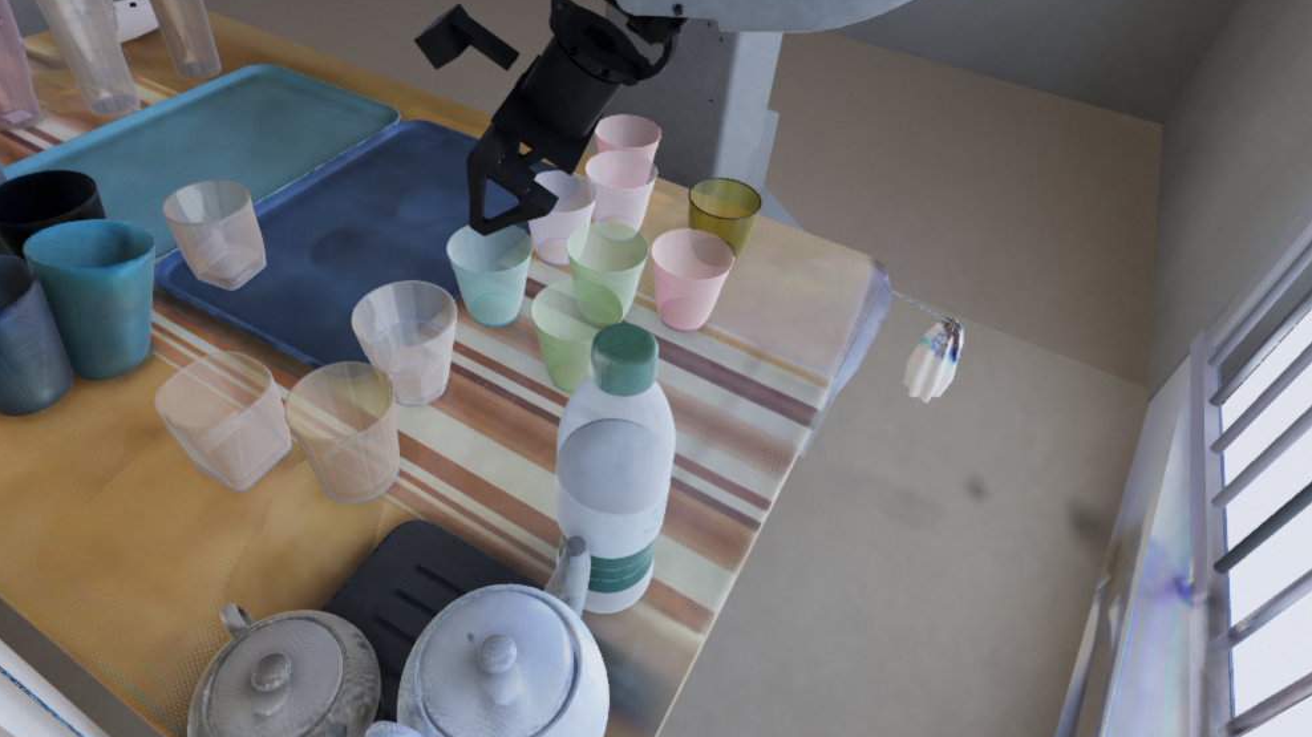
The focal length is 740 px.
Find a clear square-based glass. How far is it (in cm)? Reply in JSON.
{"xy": [199, 407], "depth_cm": 53.3}
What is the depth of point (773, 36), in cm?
93.0
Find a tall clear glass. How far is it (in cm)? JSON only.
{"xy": [195, 63], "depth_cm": 96.2}
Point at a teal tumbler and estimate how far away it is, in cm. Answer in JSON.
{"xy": [94, 302], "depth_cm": 54.9}
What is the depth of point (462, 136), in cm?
89.5
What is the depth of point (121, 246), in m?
0.601
